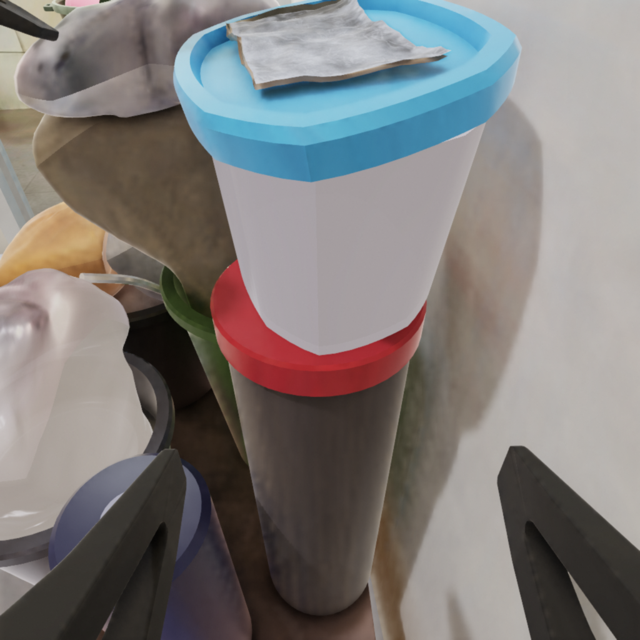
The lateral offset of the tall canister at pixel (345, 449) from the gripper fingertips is 0.7 centimeters to the right.
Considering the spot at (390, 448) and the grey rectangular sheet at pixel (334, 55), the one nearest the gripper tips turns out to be the grey rectangular sheet at pixel (334, 55).
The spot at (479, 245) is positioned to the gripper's right.
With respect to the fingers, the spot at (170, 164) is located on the left.
